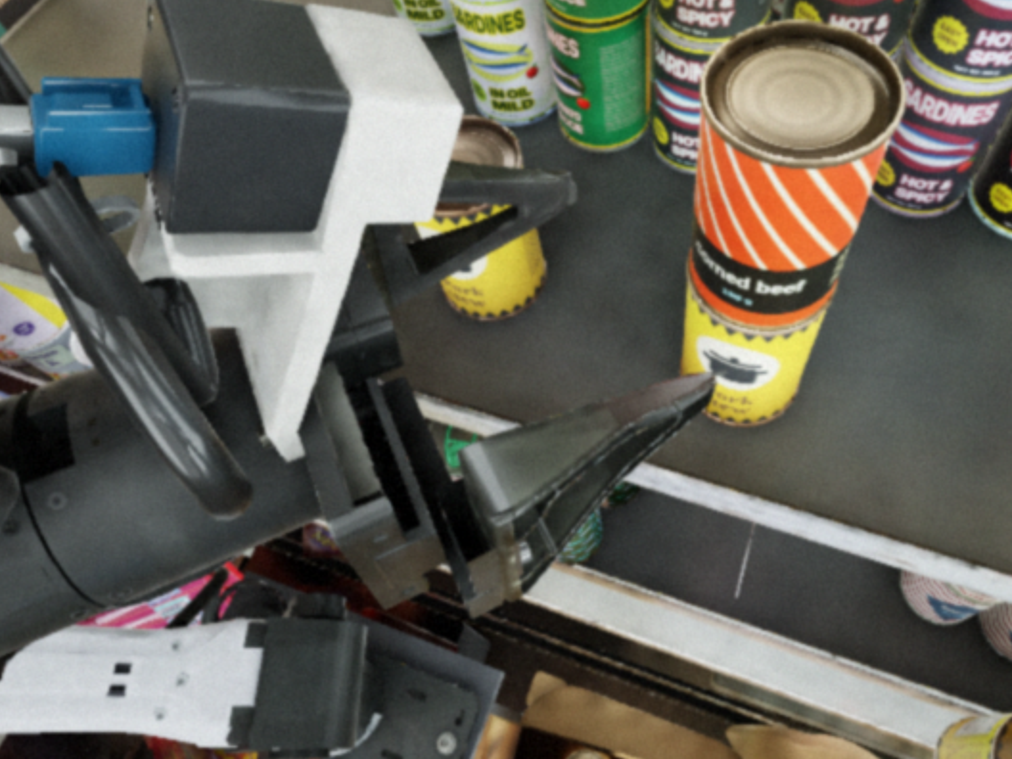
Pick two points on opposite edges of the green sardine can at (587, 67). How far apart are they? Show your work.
Physical size: about 5.0 cm
Edges: (552, 68), (649, 66)
Size in pixels = sqrt((649 - 552)^2 + (68 - 66)^2) = 97 px
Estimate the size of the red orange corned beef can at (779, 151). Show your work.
Physical size: about 9.9 cm
Edges: (717, 316), (829, 23)
Size in pixels = sqrt((829 - 717)^2 + (316 - 23)^2) = 314 px
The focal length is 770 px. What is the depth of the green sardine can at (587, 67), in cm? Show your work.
Depth = focal length * physical size / size in pixels = 770 * 5.0 / 97 = 39.7 cm
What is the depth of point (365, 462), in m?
0.17
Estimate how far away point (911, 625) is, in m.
0.56
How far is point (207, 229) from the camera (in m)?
0.12
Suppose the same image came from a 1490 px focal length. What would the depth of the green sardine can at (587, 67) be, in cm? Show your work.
Depth = focal length * physical size / size in pixels = 1490 * 5.0 / 97 = 76.8 cm
